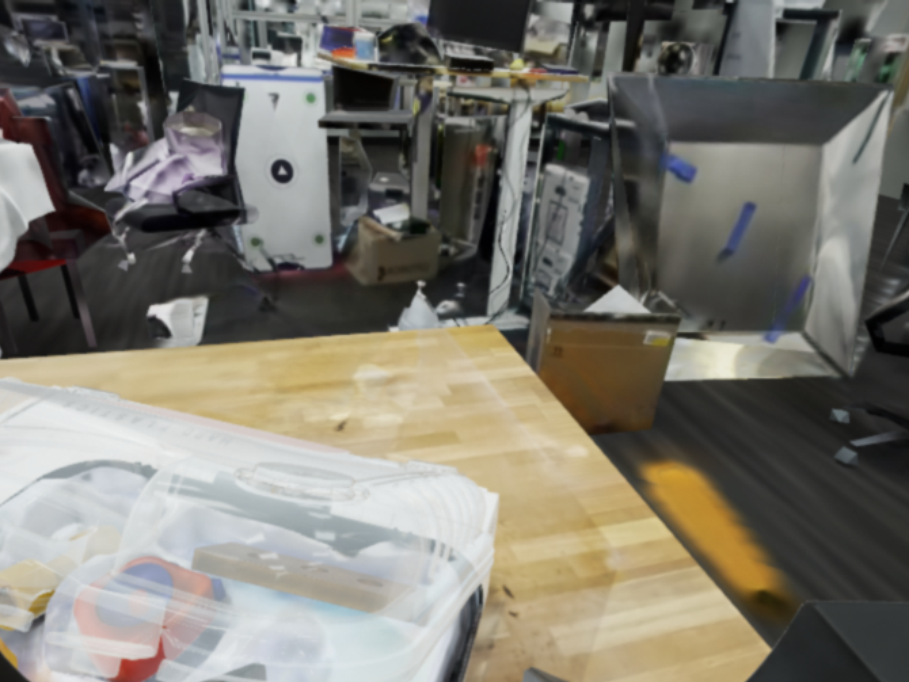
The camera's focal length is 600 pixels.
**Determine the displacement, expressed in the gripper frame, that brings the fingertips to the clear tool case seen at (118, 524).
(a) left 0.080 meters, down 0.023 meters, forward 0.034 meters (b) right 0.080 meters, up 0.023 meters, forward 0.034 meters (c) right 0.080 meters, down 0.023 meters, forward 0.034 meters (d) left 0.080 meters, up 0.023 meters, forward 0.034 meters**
d

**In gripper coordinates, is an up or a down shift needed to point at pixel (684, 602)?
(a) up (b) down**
b

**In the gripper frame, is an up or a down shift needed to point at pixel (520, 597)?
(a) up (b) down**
b

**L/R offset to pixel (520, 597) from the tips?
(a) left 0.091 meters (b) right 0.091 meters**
b

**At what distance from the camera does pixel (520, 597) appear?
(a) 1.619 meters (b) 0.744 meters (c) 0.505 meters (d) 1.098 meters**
c

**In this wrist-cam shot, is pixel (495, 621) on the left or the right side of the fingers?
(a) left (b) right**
b

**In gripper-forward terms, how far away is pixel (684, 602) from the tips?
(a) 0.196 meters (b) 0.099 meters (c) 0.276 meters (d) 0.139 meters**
c

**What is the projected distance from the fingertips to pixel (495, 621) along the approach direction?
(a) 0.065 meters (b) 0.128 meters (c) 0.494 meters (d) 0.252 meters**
d

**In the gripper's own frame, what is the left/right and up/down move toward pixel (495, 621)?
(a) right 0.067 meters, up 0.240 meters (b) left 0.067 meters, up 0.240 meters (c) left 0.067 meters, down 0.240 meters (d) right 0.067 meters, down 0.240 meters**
d

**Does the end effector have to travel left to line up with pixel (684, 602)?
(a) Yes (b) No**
b

